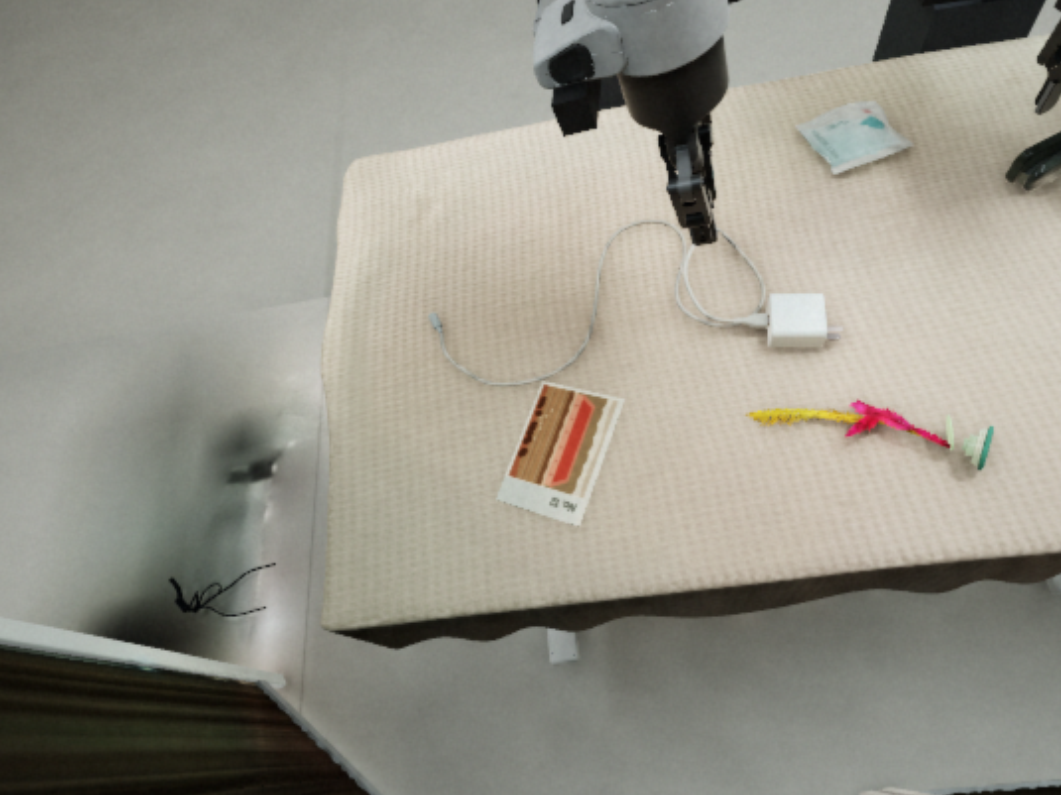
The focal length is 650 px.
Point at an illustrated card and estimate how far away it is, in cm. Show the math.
Position in the image: (580, 443)
Edges: (537, 513), (581, 390)
Size in the image = √((581 − 537)² + (513 − 390)²) = 131 px
Physical size ≈ 13.3 cm
Depth = focal length × physical size ÷ size in the image = 650 × 13.3 ÷ 131 = 66.0 cm
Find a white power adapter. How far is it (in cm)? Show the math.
Position in the image: (796, 330)
Edges: (804, 293), (804, 346)
Size in the image = 346 − 293 = 53 px
Physical size ≈ 5.4 cm
Depth = focal length × physical size ÷ size in the image = 650 × 5.4 ÷ 53 = 66.2 cm
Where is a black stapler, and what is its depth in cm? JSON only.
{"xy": [1032, 161], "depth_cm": 67.2}
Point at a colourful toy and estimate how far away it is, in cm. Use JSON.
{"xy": [875, 417], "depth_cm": 58.4}
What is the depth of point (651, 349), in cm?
66.1
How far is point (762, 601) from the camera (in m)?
0.635
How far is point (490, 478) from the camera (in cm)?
62.0
